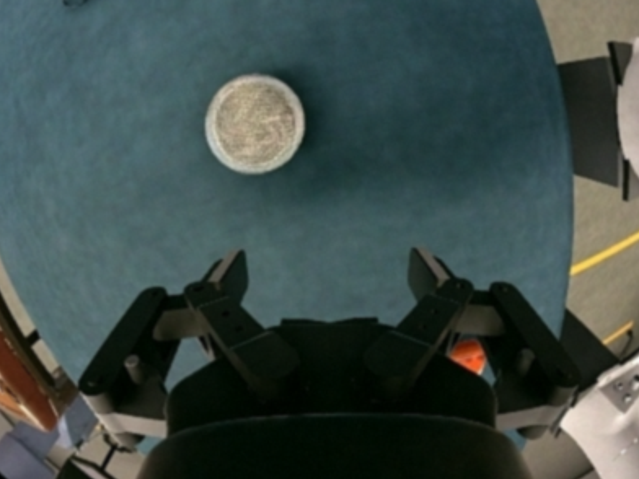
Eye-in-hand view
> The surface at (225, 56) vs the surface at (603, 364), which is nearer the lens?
surface at (225, 56)
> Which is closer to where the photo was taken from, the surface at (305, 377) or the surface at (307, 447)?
surface at (307, 447)
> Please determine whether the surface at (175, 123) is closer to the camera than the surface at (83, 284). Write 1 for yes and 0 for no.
1
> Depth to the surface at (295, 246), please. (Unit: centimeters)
22.4
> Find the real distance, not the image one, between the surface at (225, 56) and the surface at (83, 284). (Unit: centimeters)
27.7
